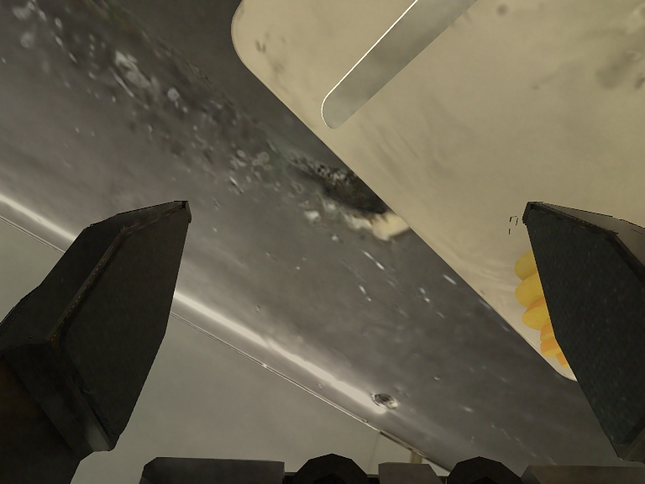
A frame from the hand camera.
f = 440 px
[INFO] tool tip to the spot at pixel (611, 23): 13 centimetres.
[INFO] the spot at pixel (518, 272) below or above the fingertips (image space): Below.
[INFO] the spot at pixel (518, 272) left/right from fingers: 10 centimetres right.
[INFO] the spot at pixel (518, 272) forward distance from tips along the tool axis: 9 centimetres.
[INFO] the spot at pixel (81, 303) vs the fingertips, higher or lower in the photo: Lower.
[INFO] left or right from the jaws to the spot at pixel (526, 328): Right.
